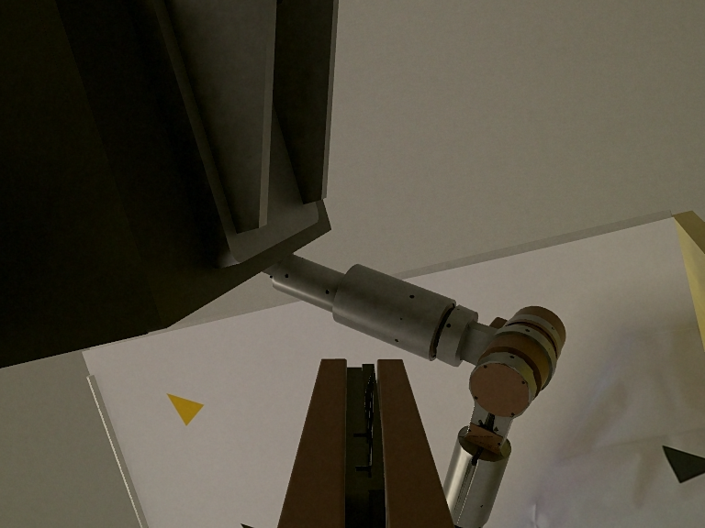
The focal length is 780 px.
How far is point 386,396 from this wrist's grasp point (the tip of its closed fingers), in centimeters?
1.8

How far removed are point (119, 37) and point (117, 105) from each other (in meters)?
0.042

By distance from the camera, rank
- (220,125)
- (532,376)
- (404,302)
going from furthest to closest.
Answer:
(404,302)
(532,376)
(220,125)

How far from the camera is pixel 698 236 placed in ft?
2.763

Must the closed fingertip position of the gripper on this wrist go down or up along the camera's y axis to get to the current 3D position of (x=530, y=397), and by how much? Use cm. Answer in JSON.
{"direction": "down", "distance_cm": 10.3}

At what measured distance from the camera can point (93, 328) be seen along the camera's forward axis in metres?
0.385

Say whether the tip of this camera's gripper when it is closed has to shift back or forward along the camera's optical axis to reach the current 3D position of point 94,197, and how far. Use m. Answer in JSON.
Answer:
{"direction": "forward", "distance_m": 0.237}

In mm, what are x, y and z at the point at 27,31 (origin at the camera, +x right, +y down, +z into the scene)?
(-150, -107, 360)

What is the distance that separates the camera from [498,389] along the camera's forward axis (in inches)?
30.84

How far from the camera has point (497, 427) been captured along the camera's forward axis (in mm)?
817

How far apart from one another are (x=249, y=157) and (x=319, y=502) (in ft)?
1.147

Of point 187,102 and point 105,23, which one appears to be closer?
point 105,23

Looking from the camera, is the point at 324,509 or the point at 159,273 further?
the point at 159,273

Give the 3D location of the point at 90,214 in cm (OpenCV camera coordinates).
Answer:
(-12.5, -2.3, 37.2)

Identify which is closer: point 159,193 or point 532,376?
point 159,193

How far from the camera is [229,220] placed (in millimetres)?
435

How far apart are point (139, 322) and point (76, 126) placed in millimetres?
97

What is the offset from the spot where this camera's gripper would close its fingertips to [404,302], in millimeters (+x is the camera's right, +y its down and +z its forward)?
(55, 13, 721)

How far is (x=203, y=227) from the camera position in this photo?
42.8cm

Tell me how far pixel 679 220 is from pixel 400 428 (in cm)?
93.3

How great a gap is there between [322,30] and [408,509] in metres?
0.467

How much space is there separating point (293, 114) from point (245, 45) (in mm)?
125

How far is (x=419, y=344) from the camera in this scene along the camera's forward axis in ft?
2.779

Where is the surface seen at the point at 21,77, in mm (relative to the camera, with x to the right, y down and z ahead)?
(-155, -88, 366)

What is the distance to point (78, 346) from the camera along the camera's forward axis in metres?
0.390

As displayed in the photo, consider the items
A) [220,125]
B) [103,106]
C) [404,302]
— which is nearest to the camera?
[103,106]

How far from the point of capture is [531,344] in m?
0.806
